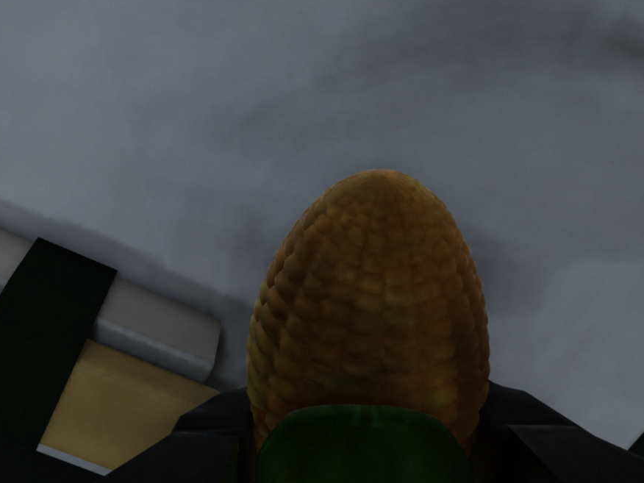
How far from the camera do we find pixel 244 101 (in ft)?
0.579

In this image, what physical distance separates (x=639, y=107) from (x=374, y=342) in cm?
10.5

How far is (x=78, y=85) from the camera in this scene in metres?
0.174

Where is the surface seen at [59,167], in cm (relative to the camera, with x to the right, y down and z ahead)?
(-6.1, -1.7, 18.4)

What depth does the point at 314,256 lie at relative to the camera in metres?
0.111

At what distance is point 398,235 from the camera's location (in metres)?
0.106

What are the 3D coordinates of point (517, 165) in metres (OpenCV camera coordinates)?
(0.046, -0.018, 0.184)

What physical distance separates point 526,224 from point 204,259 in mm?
79

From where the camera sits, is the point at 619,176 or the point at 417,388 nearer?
the point at 417,388

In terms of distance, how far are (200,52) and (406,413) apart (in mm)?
99

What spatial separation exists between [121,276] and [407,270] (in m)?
0.110

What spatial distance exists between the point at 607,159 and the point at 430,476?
100mm

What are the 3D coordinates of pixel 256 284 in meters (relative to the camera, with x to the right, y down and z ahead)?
(-0.017, 0.011, 0.198)

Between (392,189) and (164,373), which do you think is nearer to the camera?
(392,189)

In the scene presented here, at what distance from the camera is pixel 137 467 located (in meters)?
0.110

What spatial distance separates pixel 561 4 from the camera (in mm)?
167

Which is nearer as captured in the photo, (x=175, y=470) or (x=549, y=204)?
(x=175, y=470)

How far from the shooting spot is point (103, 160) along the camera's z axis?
18.3 cm

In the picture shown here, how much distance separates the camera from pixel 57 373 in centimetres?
17.1

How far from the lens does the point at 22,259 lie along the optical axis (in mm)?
181
